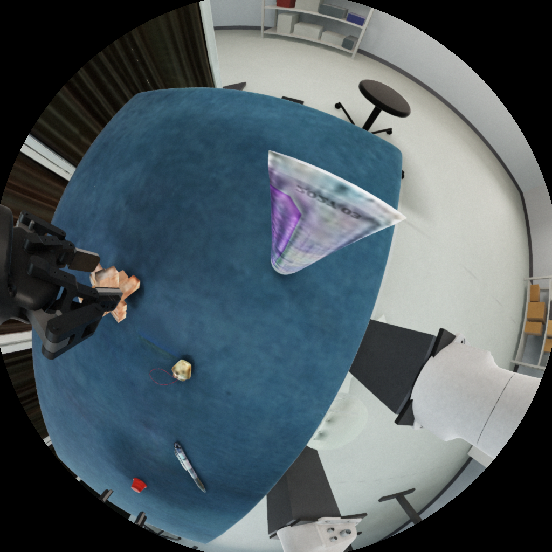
Point (366, 166) appears at a camera distance of 238 mm.
The stool seen at (375, 91) appears at a camera distance of 593 mm.
Point (160, 100) appears at a camera distance of 230 mm.
The small golden bell seen at (182, 366) appears at a camera distance of 189 mm.
